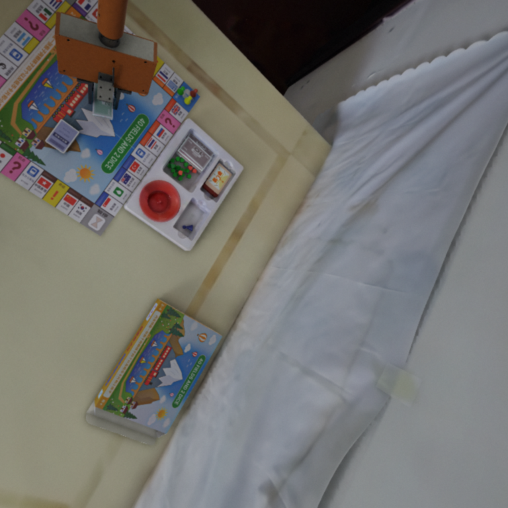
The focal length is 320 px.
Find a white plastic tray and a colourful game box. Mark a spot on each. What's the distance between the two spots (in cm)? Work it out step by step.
White plastic tray: at (194, 209), depth ≈ 83.6 cm
Colourful game box: at (176, 358), depth ≈ 80.5 cm
Gap across the image ≈ 38.5 cm
Depth gap = 83.6 − 80.5 = 3.1 cm
Total distance = √(gap across the image² + depth gap²) = √(38.5² + 3.1²) = 38.6 cm
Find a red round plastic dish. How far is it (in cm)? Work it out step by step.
Location: (155, 205)
Edges: (159, 179), (159, 222)
Apparent size = 222 − 179 = 43 px
Physical size ≈ 10.2 cm
Depth = focal length × physical size ÷ apparent size = 320 × 10.2 ÷ 43 = 75.9 cm
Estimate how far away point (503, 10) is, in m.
0.743
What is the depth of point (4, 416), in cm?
69.3
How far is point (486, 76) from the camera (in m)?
0.670
